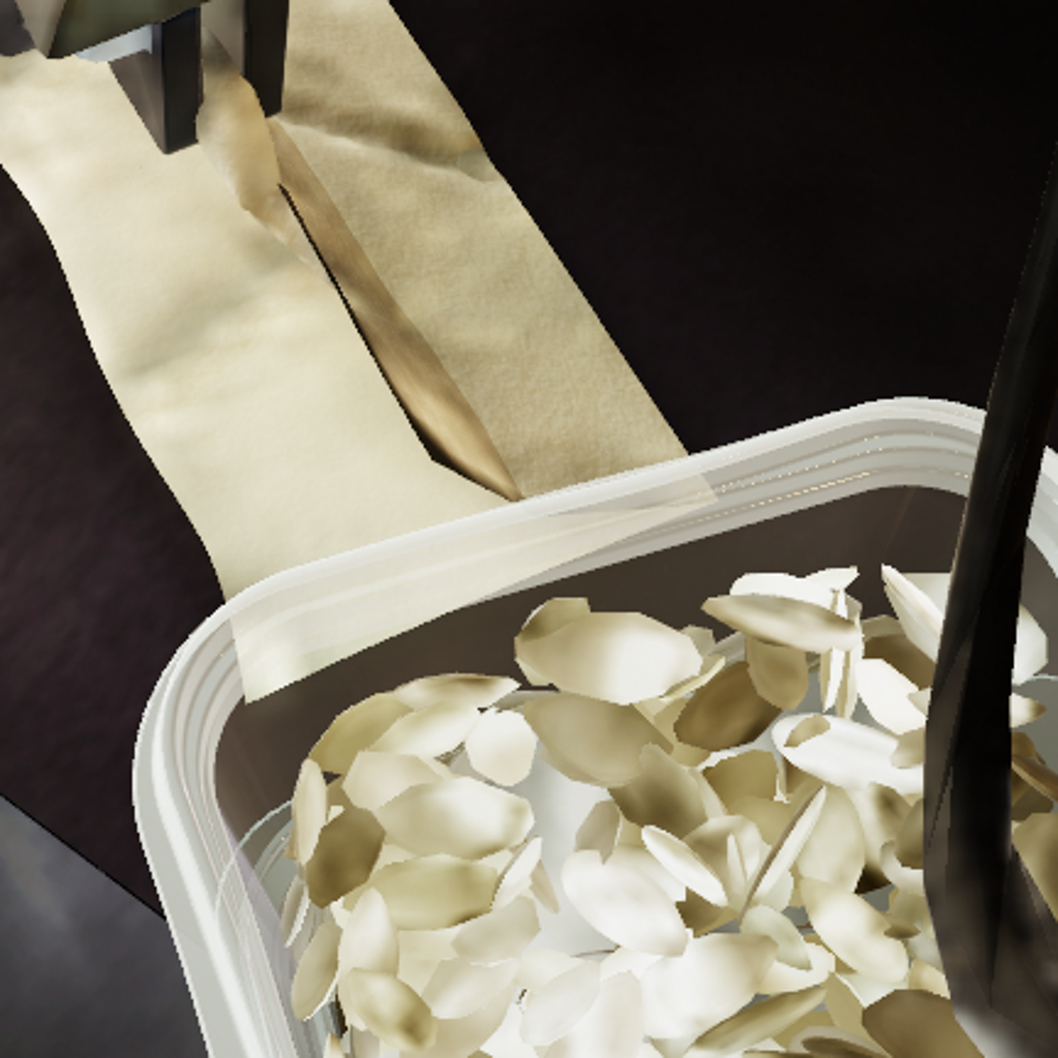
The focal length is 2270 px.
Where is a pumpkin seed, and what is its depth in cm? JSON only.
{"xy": [642, 912], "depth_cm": 29.5}
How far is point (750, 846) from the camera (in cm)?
30.1
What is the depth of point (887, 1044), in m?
0.284
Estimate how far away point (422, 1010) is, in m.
0.288
